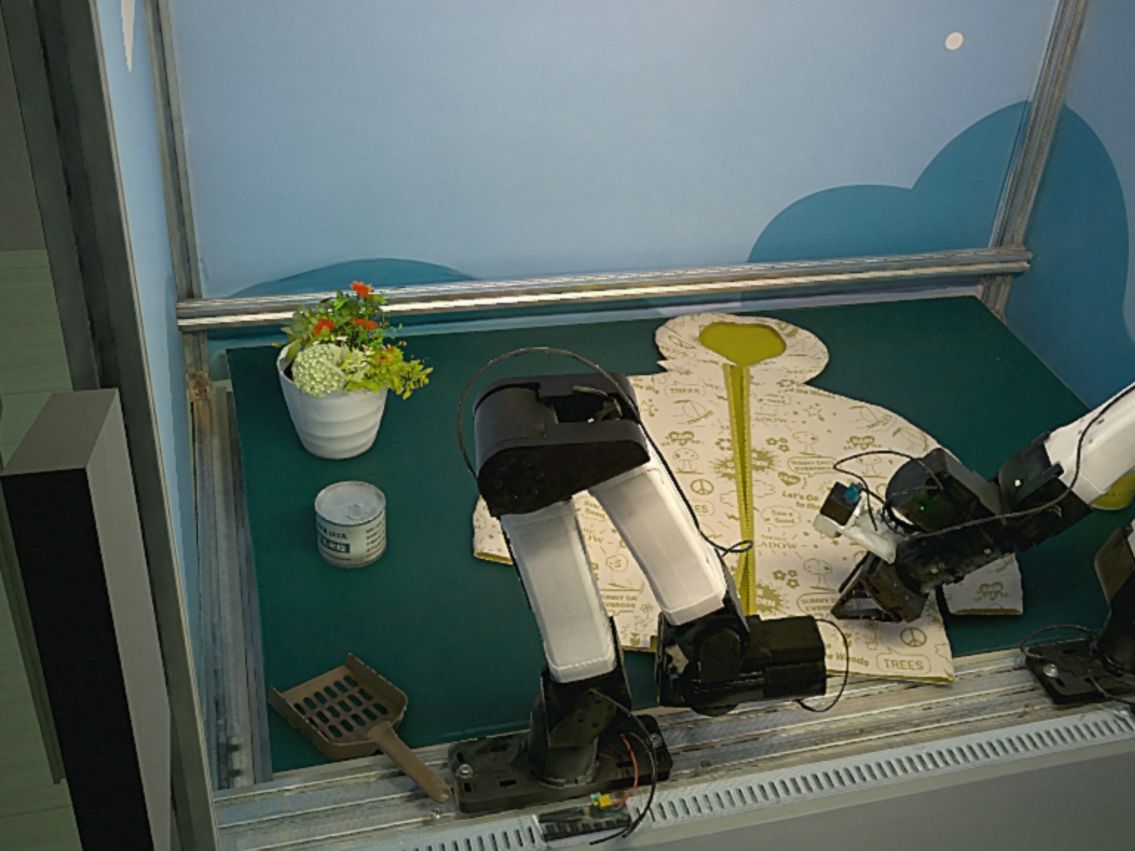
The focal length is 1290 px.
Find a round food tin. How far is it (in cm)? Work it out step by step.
Pixel: (355, 511)
Endpoints: (350, 481), (350, 568)
Apparent size = 568 - 481 = 87 px
Physical size ≈ 9.7 cm
Distance = focal length · physical size / apparent size = 1290 · 9.7 / 87 = 143.8 cm
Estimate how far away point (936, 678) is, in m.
1.325
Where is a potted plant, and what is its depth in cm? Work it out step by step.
Pixel: (349, 386)
Endpoints: (308, 309), (379, 425)
Apparent size = √((379 - 308)² + (425 - 309)²) = 136 px
Physical size ≈ 16.7 cm
Distance = focal length · physical size / apparent size = 1290 · 16.7 / 136 = 158.4 cm
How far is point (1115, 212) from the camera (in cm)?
178.4
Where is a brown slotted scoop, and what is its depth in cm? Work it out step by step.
Pixel: (367, 740)
Endpoints: (349, 757), (399, 689)
Apparent size = √((399 - 349)² + (757 - 689)²) = 84 px
Physical size ≈ 7.9 cm
Distance = focal length · physical size / apparent size = 1290 · 7.9 / 84 = 121.3 cm
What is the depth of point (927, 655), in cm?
134.0
